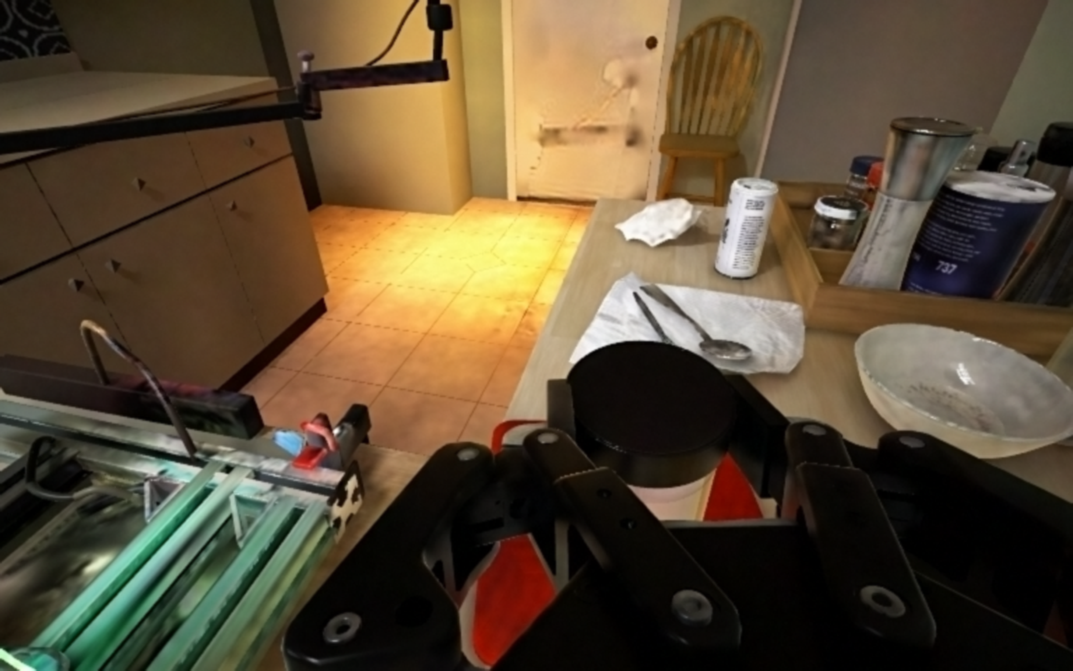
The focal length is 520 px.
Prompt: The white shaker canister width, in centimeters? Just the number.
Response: 5

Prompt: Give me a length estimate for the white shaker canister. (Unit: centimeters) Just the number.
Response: 12

